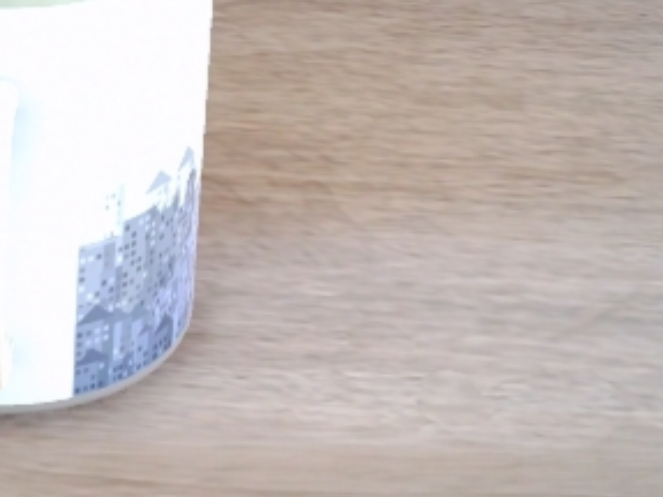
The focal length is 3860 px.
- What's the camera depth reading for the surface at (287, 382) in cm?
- 91.5 cm.
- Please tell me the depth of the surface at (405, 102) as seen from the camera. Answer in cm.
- 102.3 cm.
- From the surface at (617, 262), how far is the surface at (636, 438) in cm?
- 7.3 cm.
